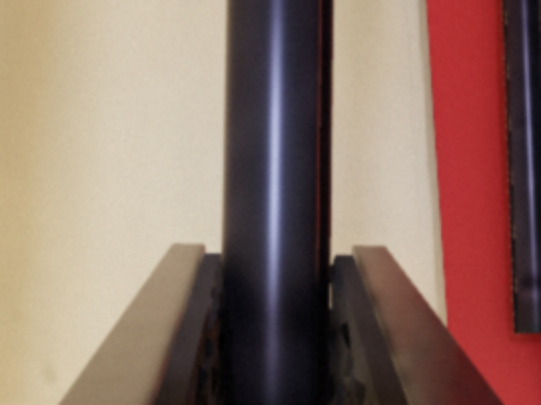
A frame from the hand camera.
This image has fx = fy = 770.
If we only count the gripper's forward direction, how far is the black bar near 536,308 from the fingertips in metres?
0.126m

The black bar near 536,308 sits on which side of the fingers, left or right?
right

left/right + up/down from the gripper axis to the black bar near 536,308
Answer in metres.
right 0.076m, then down 0.039m

